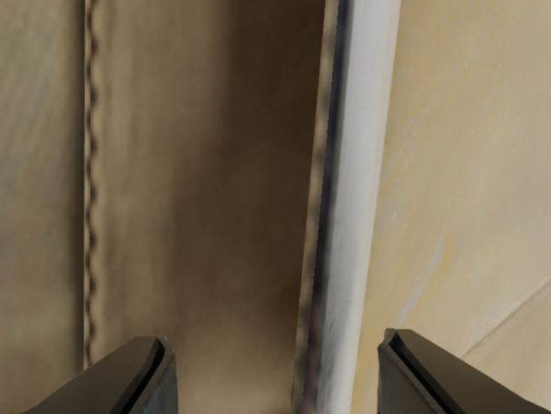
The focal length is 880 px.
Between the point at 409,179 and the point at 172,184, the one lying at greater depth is the point at 409,179.
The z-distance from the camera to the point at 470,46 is 19.4 cm.
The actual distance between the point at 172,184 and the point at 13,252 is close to 2.7 cm.
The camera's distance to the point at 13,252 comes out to 12.0 cm.
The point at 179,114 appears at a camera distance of 13.4 cm.
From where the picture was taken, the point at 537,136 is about 25.7 cm away.
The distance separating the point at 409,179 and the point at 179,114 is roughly 6.3 cm.
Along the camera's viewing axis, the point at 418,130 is 17.9 cm out.
